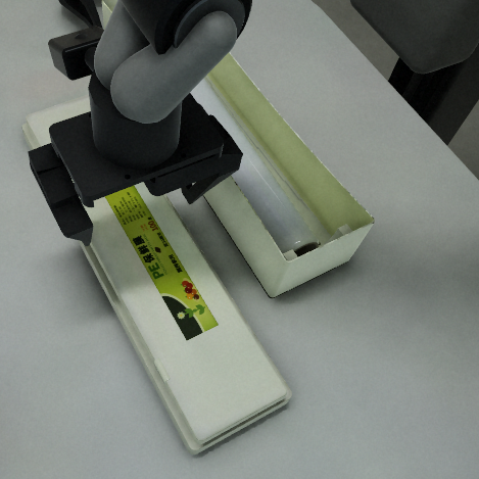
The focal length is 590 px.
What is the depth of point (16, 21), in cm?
66.4
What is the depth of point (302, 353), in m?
0.47
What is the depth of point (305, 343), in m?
0.48
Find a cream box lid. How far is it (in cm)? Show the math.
Pixel: (176, 353)
Edge pixels: (127, 336), (222, 283)
Size in the image = sqrt((222 - 127)**2 + (336 - 283)**2) = 109 px
Real size ~ 8.6 cm
Distance from the camera = focal length * real size / size in the image = 590 * 8.6 / 109 = 46.6 cm
